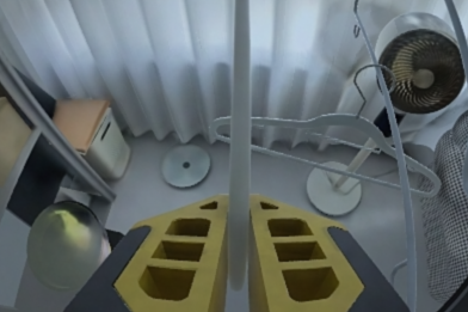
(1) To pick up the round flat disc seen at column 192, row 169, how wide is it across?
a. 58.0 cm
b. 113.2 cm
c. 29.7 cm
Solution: c
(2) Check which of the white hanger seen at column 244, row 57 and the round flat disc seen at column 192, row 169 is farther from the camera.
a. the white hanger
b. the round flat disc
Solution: b
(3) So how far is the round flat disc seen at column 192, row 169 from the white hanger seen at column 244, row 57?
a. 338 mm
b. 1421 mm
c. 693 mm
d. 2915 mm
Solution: b
